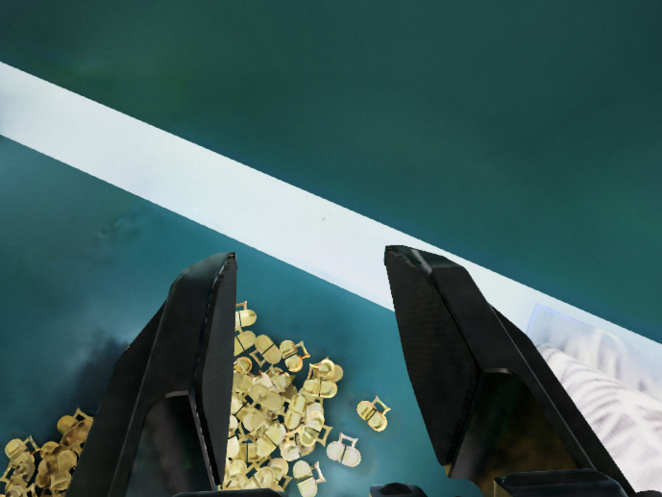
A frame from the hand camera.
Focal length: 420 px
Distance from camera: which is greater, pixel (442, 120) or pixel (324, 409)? Pixel (442, 120)
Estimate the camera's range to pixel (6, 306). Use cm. 26.2 centimeters
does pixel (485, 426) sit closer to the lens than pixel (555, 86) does Yep
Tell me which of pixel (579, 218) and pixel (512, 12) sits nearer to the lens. Pixel (579, 218)
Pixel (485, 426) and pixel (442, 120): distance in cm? 29.7 centimeters
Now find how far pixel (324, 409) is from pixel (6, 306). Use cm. 21.6 centimeters
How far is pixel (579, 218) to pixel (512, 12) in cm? 18.9 centimeters
